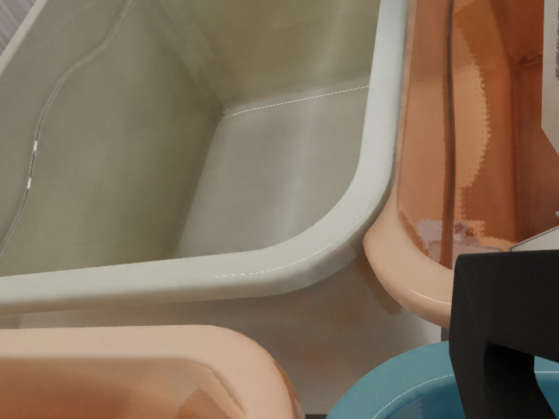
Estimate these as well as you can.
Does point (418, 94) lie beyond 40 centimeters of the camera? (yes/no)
no
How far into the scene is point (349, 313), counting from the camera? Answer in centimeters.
23.7
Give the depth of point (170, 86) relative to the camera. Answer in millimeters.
490
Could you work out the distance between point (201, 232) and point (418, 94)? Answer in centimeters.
26.2
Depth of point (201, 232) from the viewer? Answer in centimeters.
47.1
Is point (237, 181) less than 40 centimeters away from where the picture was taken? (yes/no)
no
